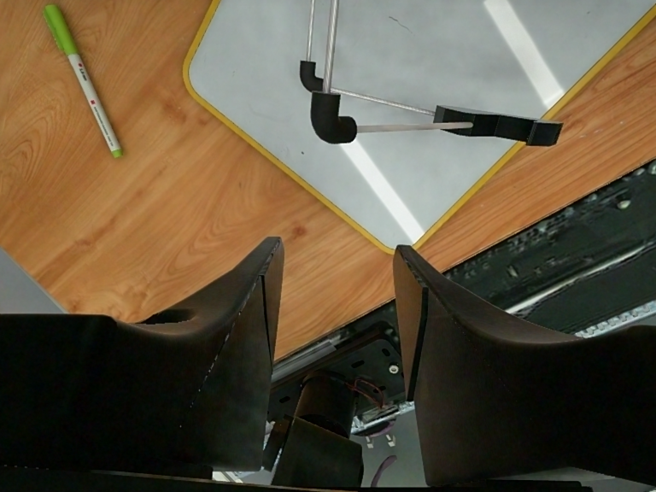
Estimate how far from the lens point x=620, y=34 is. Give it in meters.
~0.276 meters
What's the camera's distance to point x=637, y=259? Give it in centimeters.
~33.6 centimeters
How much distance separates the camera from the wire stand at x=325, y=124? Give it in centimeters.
~14.8 centimeters
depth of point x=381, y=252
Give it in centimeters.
~38.7 centimeters
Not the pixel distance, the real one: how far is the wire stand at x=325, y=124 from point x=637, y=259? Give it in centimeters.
~34.0 centimeters
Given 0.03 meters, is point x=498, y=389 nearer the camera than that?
No
